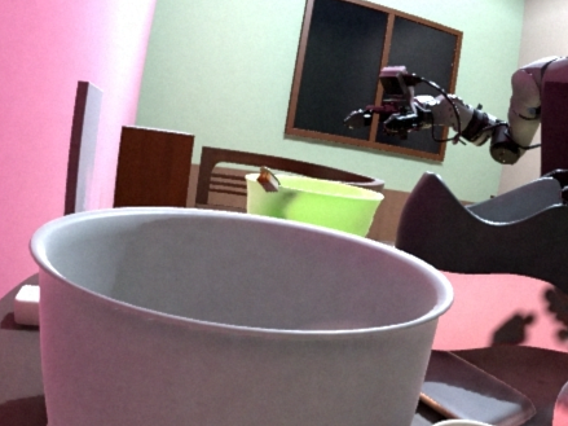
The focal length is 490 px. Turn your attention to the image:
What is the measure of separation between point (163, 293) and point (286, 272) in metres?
0.073

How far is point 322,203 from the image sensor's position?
1.857 feet

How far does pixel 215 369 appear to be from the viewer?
0.121 m

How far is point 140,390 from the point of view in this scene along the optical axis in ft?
0.409

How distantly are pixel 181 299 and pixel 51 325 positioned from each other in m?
0.137

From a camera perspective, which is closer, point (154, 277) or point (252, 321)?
point (154, 277)

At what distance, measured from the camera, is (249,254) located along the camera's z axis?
28.5 centimetres

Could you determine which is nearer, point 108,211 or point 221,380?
point 221,380

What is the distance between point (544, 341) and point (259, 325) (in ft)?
0.761

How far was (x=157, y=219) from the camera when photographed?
0.858ft

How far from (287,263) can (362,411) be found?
150 mm

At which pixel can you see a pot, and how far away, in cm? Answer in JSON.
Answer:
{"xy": [304, 369], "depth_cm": 12.5}

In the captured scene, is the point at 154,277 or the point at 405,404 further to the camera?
the point at 154,277

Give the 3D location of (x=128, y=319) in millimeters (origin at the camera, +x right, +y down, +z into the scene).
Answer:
(-42, 28, 123)

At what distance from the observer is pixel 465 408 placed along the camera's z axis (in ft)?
0.827

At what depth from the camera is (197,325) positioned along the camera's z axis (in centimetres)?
11.5

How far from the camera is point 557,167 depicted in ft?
2.076

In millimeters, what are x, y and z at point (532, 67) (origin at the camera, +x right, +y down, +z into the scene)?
(394, -238, 684)
